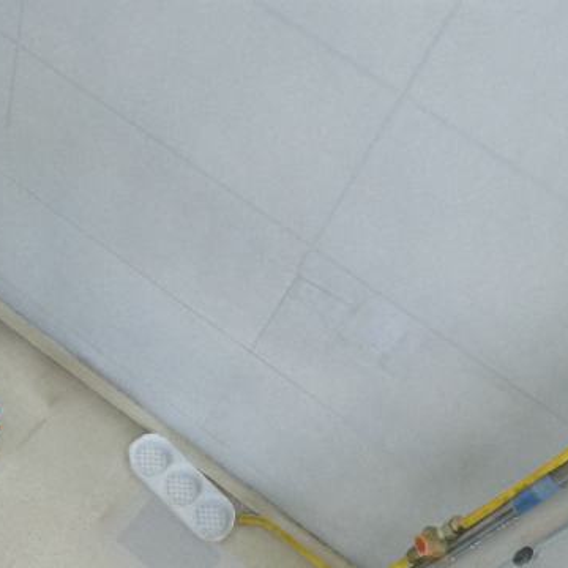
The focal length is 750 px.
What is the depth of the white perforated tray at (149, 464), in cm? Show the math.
Real size ~ 28.2 cm
Edges: (134, 440), (229, 533)
Size in pixels = sqrt((229 - 134)**2 + (533 - 440)**2) = 133 px
Distance from the camera = focal length * real size / size in pixels = 750 * 28.2 / 133 = 159.0 cm
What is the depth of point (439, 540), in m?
1.184
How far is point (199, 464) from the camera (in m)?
1.666
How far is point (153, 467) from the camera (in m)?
1.632
